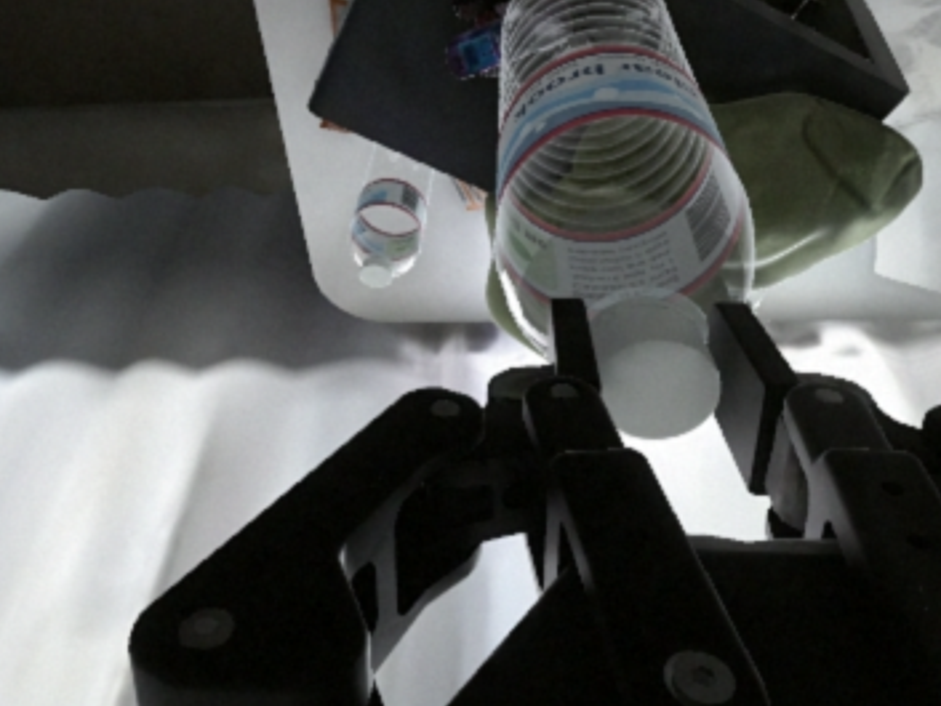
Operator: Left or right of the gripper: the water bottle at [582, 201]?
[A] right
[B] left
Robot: B
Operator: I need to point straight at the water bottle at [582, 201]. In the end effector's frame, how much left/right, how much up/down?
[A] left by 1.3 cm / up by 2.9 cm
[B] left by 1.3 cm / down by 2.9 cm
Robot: A
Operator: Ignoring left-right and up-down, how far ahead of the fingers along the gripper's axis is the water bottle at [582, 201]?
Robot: 1.2 cm
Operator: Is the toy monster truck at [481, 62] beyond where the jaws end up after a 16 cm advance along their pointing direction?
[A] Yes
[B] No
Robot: A
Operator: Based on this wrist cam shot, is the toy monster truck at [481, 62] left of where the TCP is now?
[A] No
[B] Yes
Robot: B
